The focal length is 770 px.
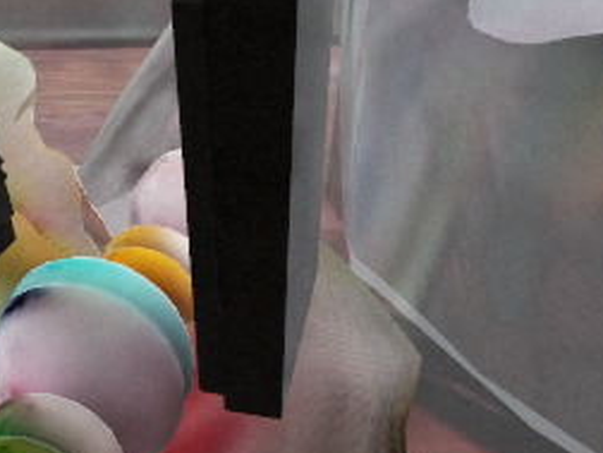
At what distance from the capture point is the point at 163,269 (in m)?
0.114

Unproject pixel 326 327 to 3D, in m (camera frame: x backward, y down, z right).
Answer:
(-0.110, 0.014, 0.003)

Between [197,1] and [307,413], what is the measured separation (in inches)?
2.28

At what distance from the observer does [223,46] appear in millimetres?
64

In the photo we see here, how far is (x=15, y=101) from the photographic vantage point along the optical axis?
226 mm

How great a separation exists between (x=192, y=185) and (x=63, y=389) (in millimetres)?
34

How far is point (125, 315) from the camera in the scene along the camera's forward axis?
0.095 meters

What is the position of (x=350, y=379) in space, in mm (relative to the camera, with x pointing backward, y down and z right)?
(-103, 20, 6)

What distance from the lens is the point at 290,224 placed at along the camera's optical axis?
0.074 metres

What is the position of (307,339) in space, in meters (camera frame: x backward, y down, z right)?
(-0.107, 0.015, 0.001)

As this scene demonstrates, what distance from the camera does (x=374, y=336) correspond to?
0.363 ft

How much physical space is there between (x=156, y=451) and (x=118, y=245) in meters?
0.035

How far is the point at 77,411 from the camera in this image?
8.6 centimetres

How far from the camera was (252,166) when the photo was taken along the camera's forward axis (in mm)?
70

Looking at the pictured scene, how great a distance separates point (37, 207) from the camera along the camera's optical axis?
21.1 cm
